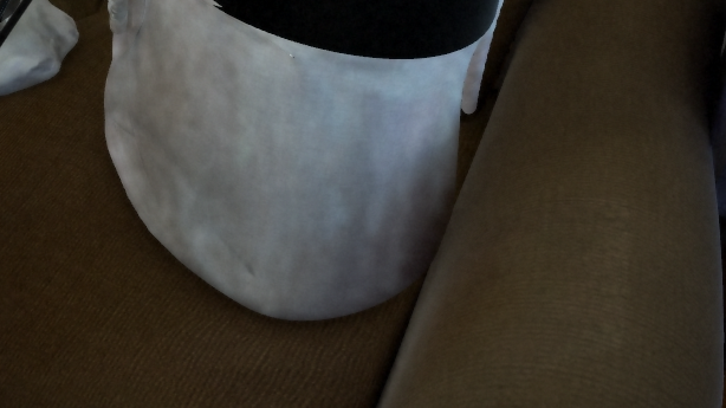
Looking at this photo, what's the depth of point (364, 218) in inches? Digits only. 29.9
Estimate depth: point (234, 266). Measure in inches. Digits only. 33.2
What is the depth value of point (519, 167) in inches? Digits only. 30.1
